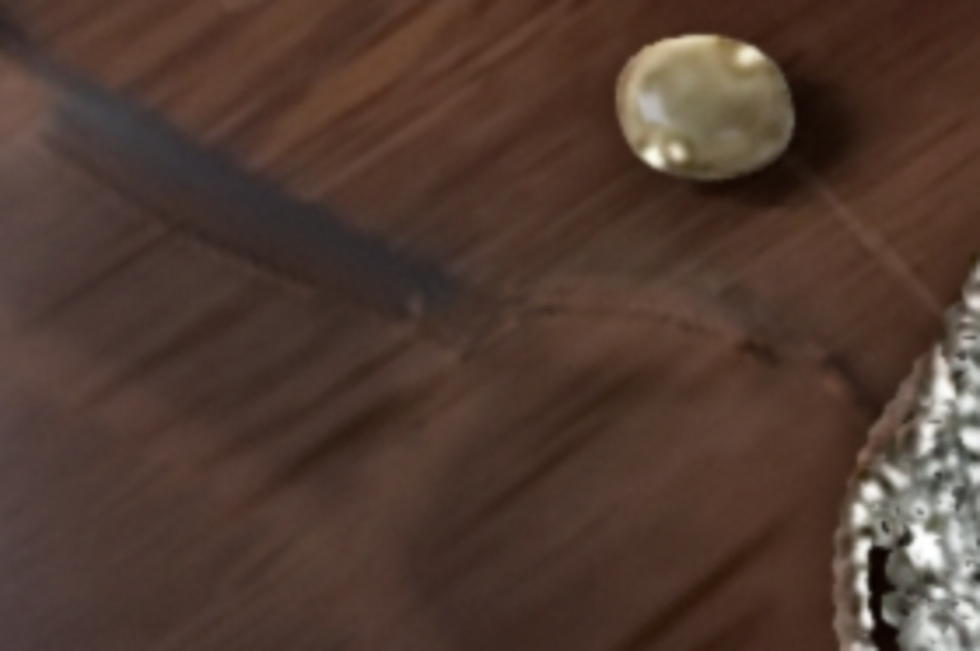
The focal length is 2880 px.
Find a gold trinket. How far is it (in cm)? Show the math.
Pixel: (698, 96)
Edges: (619, 115), (790, 99)
Size in the image = sqrt((790 - 619)^2 + (115 - 99)^2) = 172 px
Actual size ≈ 1.4 cm
Depth = focal length * actual size / size in the image = 2880 * 1.4 / 172 = 23.4 cm
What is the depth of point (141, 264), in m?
0.23
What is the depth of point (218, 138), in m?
0.24
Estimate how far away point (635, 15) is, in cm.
24.3
